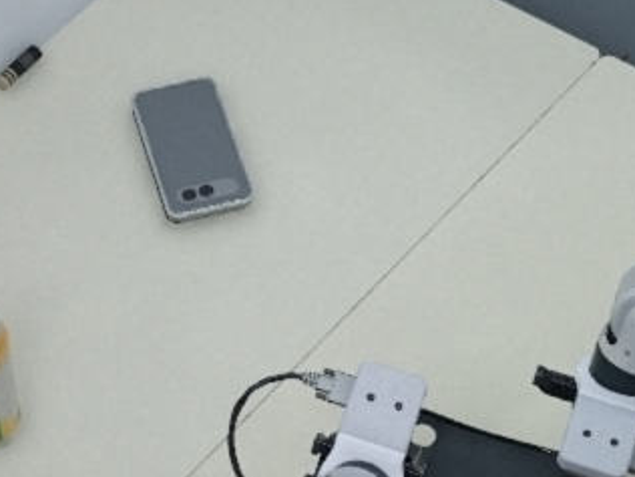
**Question:** How far is the spot at pixel (x=238, y=95) from where the picture was taken?
**Answer:** 2.49 metres

**Question:** Now find how far the grey phone seen at (x=183, y=178) is from the spot at pixel (x=135, y=300).
**Answer:** 0.12 metres

**Question:** The spot at pixel (x=294, y=363) is how far from the spot at pixel (x=330, y=43)?
**Answer:** 0.36 metres

**Question:** Which sits closer to the camera, the spot at pixel (x=567, y=379) or the spot at pixel (x=543, y=135), in this frame?
**Answer:** the spot at pixel (x=567, y=379)

**Question:** distance camera the spot at pixel (x=330, y=43)
**Answer:** 2.53 metres

**Question:** What is the distance between the camera and the spot at pixel (x=294, y=363)?
**Answer:** 2.29 metres

**Question:** How far is the grey phone seen at (x=183, y=178) from me, looking through this camera?
**Answer:** 2.40 metres

**Question:** Is the gap between the camera and the spot at pixel (x=135, y=300) smaller than 5 metres?
**Answer:** yes

